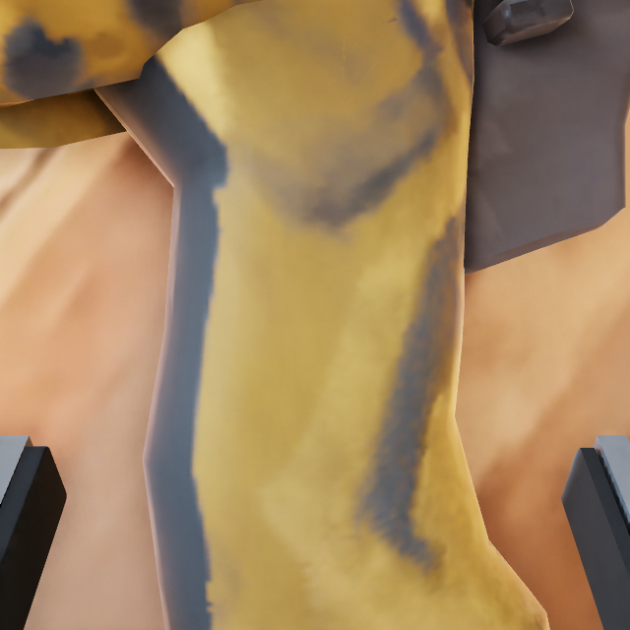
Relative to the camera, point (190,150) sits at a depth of 0.09 metres.
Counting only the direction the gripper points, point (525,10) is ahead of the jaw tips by 0.03 metres.
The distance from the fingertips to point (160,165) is 0.05 metres.
